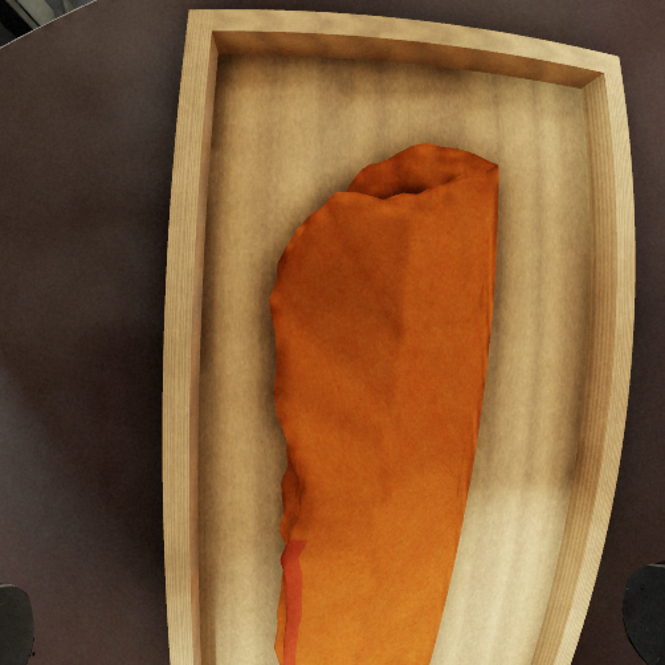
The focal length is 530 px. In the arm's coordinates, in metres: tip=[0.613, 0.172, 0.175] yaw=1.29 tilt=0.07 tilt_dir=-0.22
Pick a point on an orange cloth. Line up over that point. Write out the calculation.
Orange cloth: pixel (347, 608)
Going straight down, the gripper lands at: (308, 433)
Offset right in the picture ≈ 0.014 m
Offset up in the picture ≈ -0.062 m
Picture right, in the arm's axes = (cos(yaw), sin(yaw)) = (cos(1.29), sin(1.29)) = (0.277, 0.961)
Picture up, in the arm's axes = (-sin(yaw), cos(yaw)) = (-0.961, 0.277)
Move = offset right × picture right + offset up × picture up = 0.014 × (0.277, 0.961) + (-0.062) × (-0.961, 0.277) = (0.063, -0.004) m
Target = tip + move = (0.613, 0.172) + (0.063, -0.004) = (0.676, 0.168) m
Distance to move = √(0.063² + (-0.004)²) = 0.063 m
Lined up before moving (within 0.02 m)? 0.063 ≥ 0.02, so no
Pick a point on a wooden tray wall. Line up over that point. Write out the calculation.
Wooden tray wall: pixel (620, 224)
Going straight down, the gripper lands at: (308, 433)
Offset right in the picture ≈ 0.103 m
Offset up in the picture ≈ 0.065 m
Picture right, in the arm's axes = (cos(yaw), sin(yaw)) = (cos(1.29), sin(1.29)) = (0.277, 0.961)
Picture up, in the arm's axes = (-sin(yaw), cos(yaw)) = (-0.961, 0.277)
Move = offset right × picture right + offset up × picture up = 0.103 × (0.277, 0.961) + 0.065 × (-0.961, 0.277) = (-0.034, 0.117) m
Target = tip + move = (0.613, 0.172) + (-0.034, 0.117) = (0.579, 0.289) m
Distance to move = √((-0.034)² + 0.117²) = 0.122 m
Lined up before moving (within 0.02 m)? 0.122 ≥ 0.02, so no
